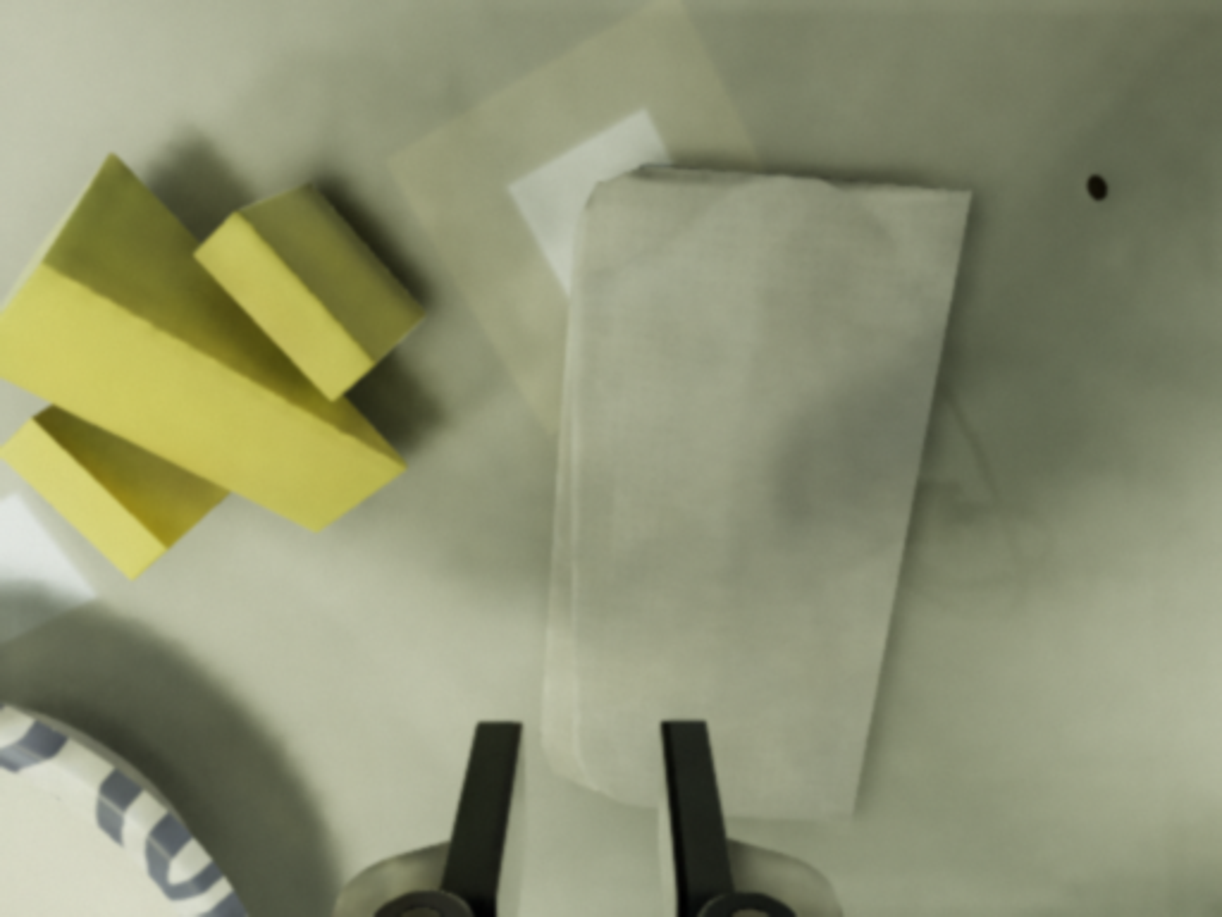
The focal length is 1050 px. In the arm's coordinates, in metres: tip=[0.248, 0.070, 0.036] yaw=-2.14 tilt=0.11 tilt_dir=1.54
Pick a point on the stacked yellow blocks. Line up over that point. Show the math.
Stacked yellow blocks: at (325, 273)
Where the gripper would land: (619, 617)
Offset right in the picture ~ -0.045 m
Offset up in the picture ~ 0.069 m
Picture right, in the arm's axes = (cos(yaw), sin(yaw)) = (cos(-2.14), sin(-2.14)) = (-0.539, -0.842)
Picture up, in the arm's axes = (-sin(yaw), cos(yaw)) = (0.842, -0.539)
Move = offset right * picture right + offset up * picture up = -0.045 * (-0.539, -0.842) + 0.069 * (0.842, -0.539) = (0.082, 0.001) m
New position = tip + move = (0.248, 0.070) + (0.082, 0.001) = (0.330, 0.071) m
Distance to move = sqrt(0.082**2 + 0.001**2) = 0.082 m
Lined up to begin with (within 0.02 m)? 0.082 >= 0.02, so no
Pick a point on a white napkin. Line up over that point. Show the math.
White napkin: at (707, 488)
Where the gripper would land: (619, 617)
Offset right in the picture ~ 0.016 m
Offset up in the picture ~ 0.028 m
Picture right, in the arm's axes = (cos(yaw), sin(yaw)) = (cos(-2.14), sin(-2.14)) = (-0.539, -0.842)
Picture up, in the arm's axes = (-sin(yaw), cos(yaw)) = (0.842, -0.539)
Move = offset right * picture right + offset up * picture up = 0.016 * (-0.539, -0.842) + 0.028 * (0.842, -0.539) = (0.015, -0.029) m
New position = tip + move = (0.248, 0.070) + (0.015, -0.029) = (0.263, 0.041) m
Distance to move = sqrt(0.015**2 + (-0.029)**2) = 0.033 m
Lined up to begin with (within 0.02 m)? 0.033 >= 0.02, so no
